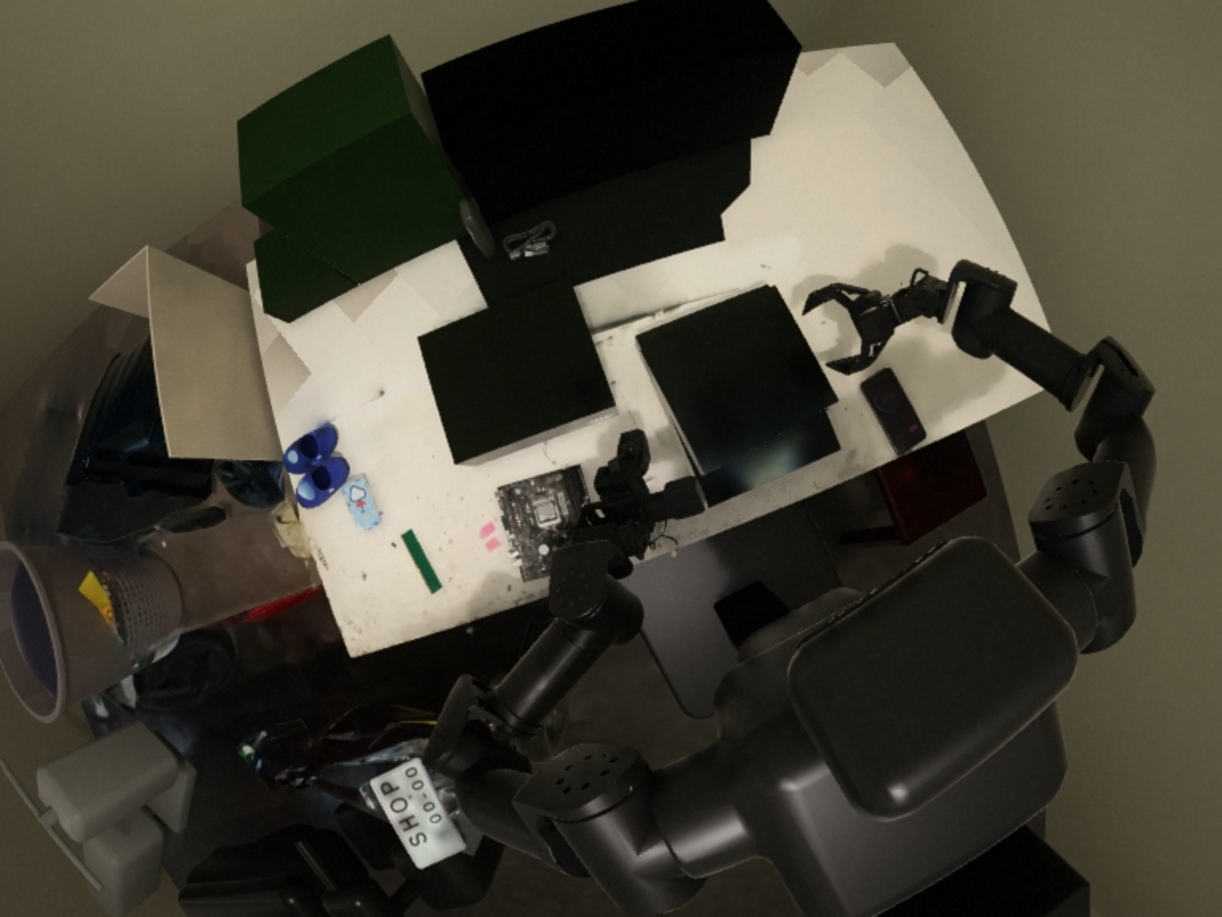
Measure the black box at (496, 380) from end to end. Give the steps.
True size ≈ 29.0 cm
Opposite edges: (436, 402), (595, 345)
Apparent size = sqrt((595 - 436)^2 + (402 - 345)^2) = 169 px
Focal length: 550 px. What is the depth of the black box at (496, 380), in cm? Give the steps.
Depth = focal length * true size / apparent size = 550 * 29.0 / 169 = 94.4 cm
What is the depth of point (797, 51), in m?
0.74
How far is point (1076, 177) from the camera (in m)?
0.88
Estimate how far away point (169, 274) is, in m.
0.81
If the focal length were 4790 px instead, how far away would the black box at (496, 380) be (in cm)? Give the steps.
Depth = focal length * true size / apparent size = 4790 * 29.0 / 169 = 822.0 cm
